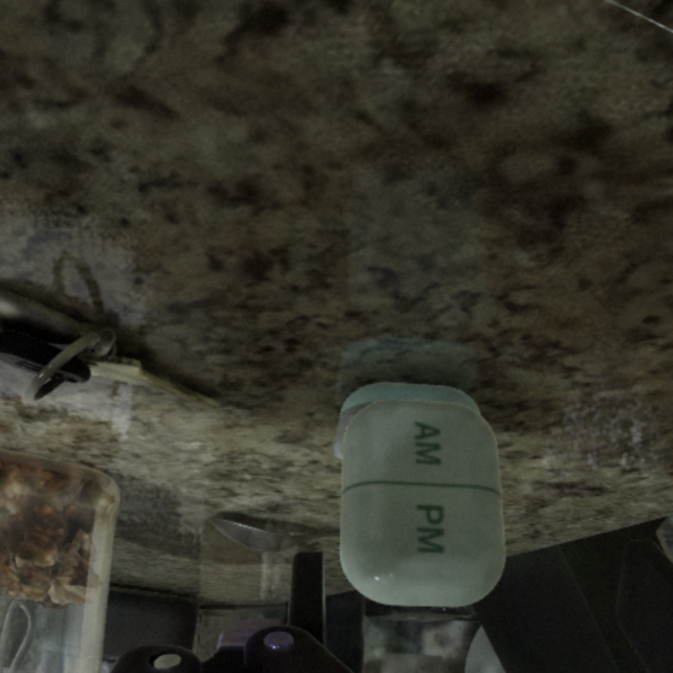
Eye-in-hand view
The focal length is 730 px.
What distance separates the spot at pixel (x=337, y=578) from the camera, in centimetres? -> 58.9 cm
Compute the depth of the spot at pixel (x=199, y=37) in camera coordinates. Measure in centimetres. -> 11.0 cm
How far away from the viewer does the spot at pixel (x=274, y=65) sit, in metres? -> 0.116 m
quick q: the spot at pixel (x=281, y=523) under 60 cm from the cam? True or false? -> true
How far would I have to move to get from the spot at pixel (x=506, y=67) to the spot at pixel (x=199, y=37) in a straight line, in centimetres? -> 5.0 cm
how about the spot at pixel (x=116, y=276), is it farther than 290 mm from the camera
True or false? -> false
